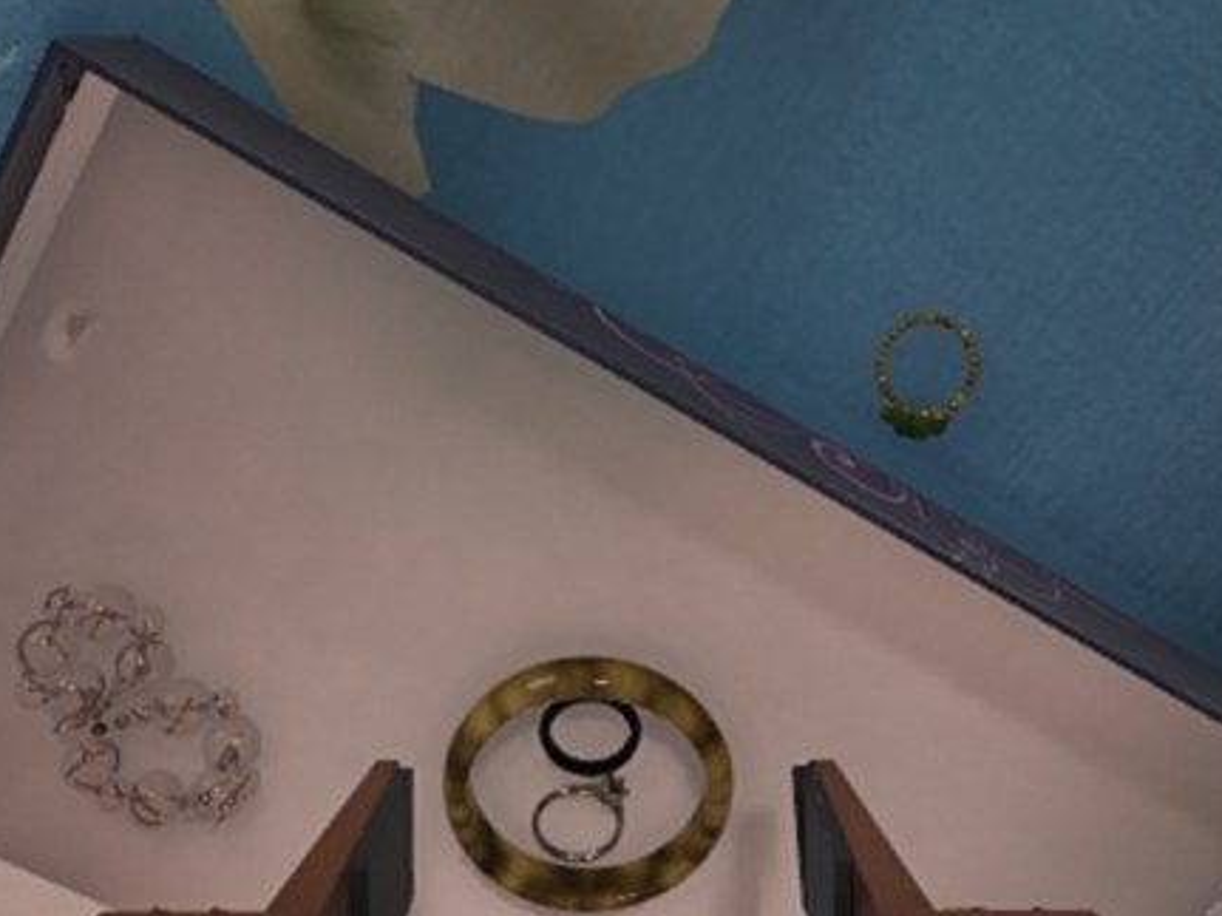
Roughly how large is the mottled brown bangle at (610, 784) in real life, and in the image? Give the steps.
True size ~ 6.2 cm
Edge pixels: (443, 784), (733, 784)
Size in the image = 733 - 443 = 290 px
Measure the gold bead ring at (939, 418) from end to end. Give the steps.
True size ~ 2.4 cm
Edge pixels: (928, 312), (928, 436)
Size in the image = 436 - 312 = 124 px
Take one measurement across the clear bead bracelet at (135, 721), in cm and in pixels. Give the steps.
True size ~ 5.9 cm
Edge pixels: (42, 615), (223, 822)
Size in the image = sqrt((223 - 42)**2 + (822 - 615)**2) = 275 px
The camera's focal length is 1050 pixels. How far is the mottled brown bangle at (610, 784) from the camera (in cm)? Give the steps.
Depth = focal length * true size / size in the image = 1050 * 6.2 / 290 = 22.4 cm
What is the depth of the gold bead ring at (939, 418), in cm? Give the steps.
Depth = focal length * true size / size in the image = 1050 * 2.4 / 124 = 20.3 cm
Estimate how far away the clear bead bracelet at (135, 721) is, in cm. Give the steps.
Depth = focal length * true size / size in the image = 1050 * 5.9 / 275 = 22.5 cm
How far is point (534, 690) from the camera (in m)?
0.218
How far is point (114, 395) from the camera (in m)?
0.211
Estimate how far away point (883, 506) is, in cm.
19.5
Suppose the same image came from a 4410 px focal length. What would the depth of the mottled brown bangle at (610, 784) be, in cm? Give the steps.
Depth = focal length * true size / size in the image = 4410 * 6.2 / 290 = 94.3 cm
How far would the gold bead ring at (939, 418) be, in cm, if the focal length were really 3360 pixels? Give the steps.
Depth = focal length * true size / size in the image = 3360 * 2.4 / 124 = 65.0 cm
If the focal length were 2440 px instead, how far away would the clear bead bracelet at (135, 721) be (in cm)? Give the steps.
Depth = focal length * true size / size in the image = 2440 * 5.9 / 275 = 52.3 cm
